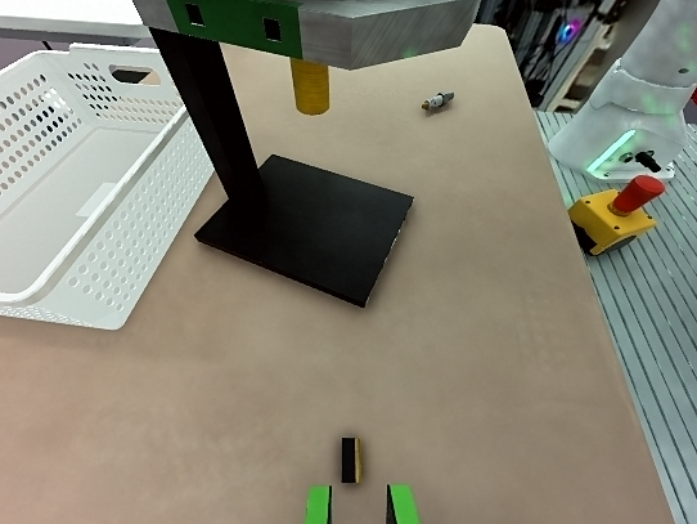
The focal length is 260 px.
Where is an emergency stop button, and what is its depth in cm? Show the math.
Location: (590, 220)
Edges: (612, 189), (632, 241)
Apparent size = √((632 − 612)² + (241 − 189)²) = 56 px
Real size ≈ 8.7 cm
Depth = focal length × real size ÷ apparent size = 260 × 8.7 ÷ 56 = 40.4 cm
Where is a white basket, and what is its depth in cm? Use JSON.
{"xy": [118, 215], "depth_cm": 18.6}
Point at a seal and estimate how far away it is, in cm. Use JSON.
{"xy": [354, 451], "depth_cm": 16.5}
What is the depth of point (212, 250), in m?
0.250
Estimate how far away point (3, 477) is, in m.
0.162
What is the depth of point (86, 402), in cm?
18.3
